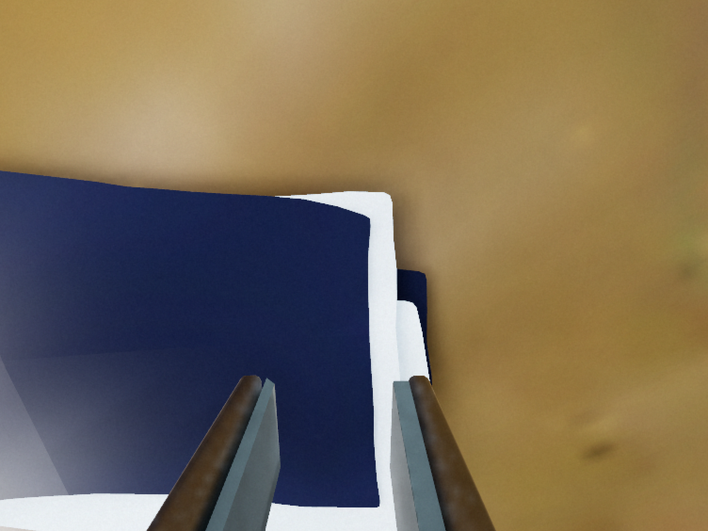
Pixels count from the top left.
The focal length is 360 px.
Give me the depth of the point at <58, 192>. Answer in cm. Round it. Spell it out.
Twelve centimetres
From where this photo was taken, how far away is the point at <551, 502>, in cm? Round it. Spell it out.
Thirteen centimetres
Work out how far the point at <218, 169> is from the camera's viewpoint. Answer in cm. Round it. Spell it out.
Twelve centimetres
